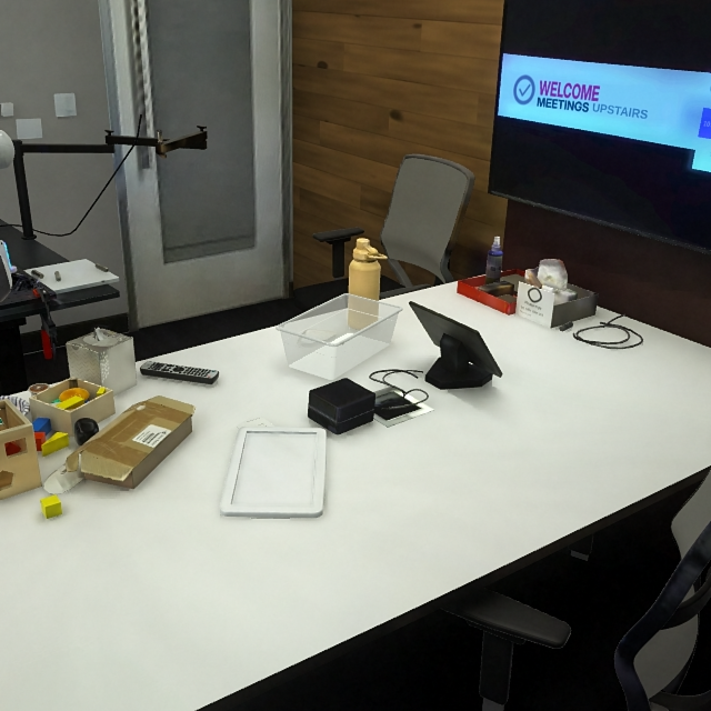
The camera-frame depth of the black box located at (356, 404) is 1.8 m.
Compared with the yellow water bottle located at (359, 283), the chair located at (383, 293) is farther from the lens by 0.8 m.
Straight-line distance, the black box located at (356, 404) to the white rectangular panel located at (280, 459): 0.2 m.
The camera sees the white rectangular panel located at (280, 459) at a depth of 1.7 m.
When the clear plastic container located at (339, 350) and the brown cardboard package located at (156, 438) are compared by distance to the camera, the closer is the brown cardboard package.
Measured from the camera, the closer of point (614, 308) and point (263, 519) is point (263, 519).
